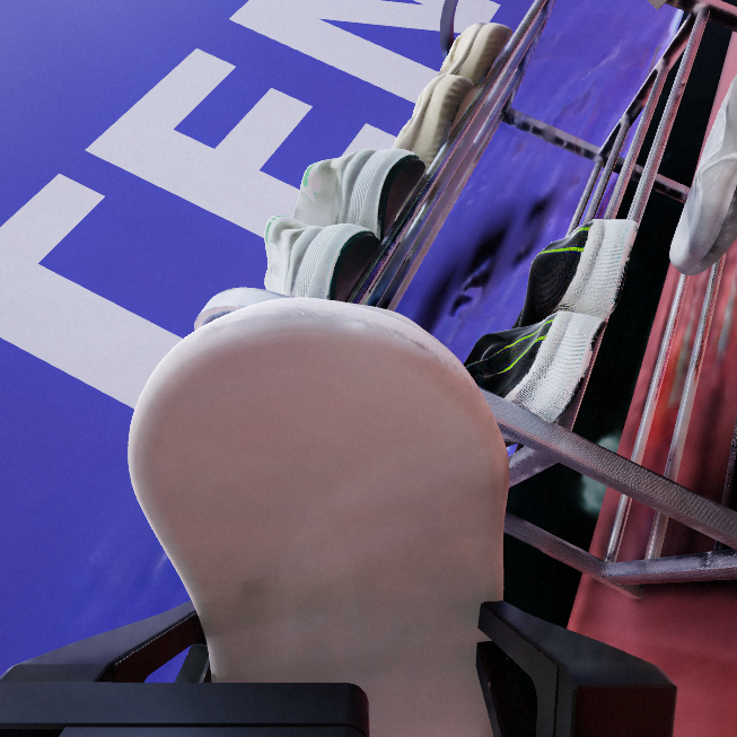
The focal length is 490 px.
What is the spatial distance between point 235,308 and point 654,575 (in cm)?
40.5

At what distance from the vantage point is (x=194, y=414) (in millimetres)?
93

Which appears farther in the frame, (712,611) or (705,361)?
(705,361)

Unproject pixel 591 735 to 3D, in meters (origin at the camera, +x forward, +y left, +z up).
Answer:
(0.086, -0.040, -0.066)

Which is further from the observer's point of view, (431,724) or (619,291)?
(619,291)

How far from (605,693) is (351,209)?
339 millimetres

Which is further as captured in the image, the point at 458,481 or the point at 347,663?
the point at 347,663

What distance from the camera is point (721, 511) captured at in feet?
1.000

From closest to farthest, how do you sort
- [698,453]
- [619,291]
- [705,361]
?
1. [619,291]
2. [698,453]
3. [705,361]

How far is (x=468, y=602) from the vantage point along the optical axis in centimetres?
14.1

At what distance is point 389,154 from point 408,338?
313mm

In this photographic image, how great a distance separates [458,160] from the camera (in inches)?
19.80

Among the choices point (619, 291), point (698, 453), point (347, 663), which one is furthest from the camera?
point (698, 453)

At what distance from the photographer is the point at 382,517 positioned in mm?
119

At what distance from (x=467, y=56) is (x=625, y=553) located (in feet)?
1.720

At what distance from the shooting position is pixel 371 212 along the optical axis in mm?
361

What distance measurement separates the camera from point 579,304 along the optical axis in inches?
13.69

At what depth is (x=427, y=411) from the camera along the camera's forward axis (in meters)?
0.095

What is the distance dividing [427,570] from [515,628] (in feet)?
0.087

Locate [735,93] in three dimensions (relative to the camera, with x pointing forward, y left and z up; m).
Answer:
(0.361, -0.262, 0.197)

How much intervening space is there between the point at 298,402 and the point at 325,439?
0.011m

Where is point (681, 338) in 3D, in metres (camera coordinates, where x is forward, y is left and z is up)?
(0.663, -0.416, 0.040)

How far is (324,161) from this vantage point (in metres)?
0.377
